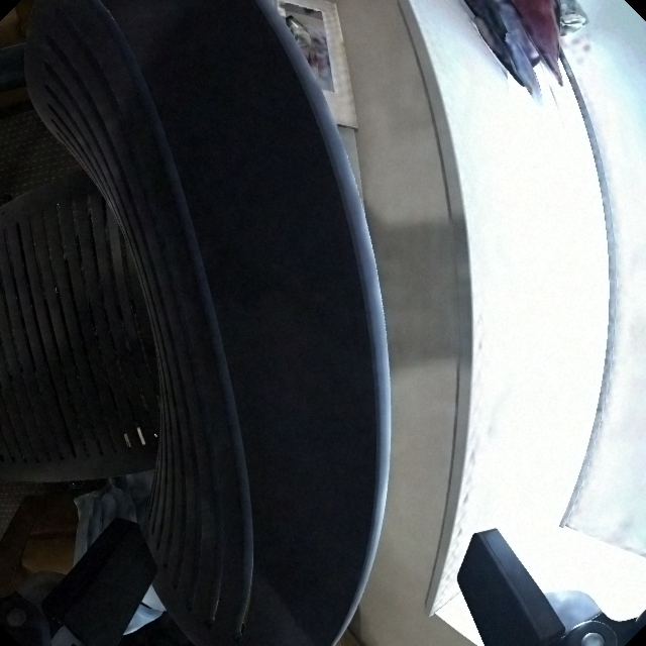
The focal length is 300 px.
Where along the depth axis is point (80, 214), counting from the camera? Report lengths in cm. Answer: 33.5
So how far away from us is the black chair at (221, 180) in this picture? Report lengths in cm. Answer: 7.2
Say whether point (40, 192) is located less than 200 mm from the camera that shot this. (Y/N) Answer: N
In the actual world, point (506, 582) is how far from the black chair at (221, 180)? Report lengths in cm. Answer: 11.8
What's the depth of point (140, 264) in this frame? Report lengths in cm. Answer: 15.4
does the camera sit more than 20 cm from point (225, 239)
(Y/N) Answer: N
